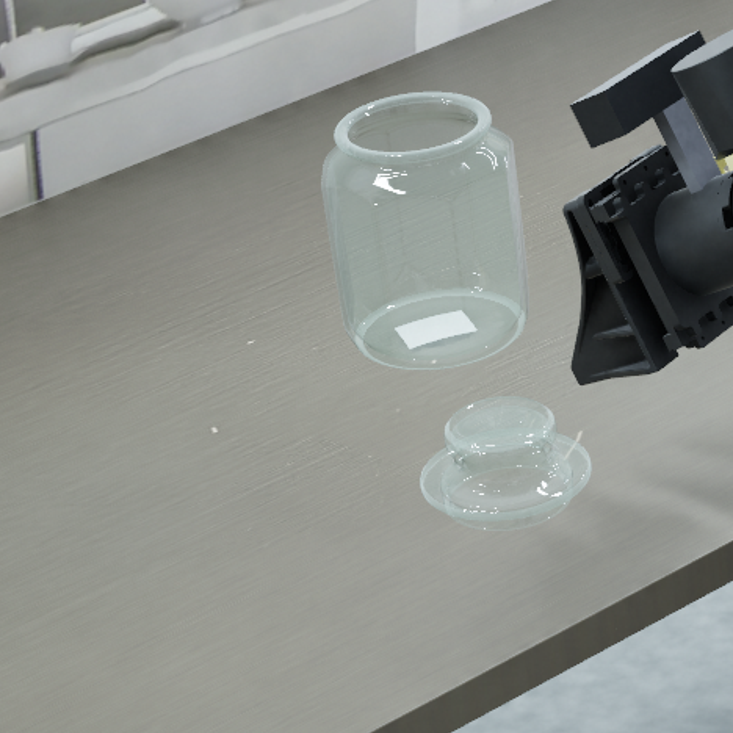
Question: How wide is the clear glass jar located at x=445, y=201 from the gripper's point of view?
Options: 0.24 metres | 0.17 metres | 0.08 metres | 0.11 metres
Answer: 0.11 metres

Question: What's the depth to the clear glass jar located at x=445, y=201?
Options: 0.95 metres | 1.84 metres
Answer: 1.84 metres

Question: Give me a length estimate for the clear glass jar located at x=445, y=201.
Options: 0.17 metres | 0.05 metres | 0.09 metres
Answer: 0.17 metres

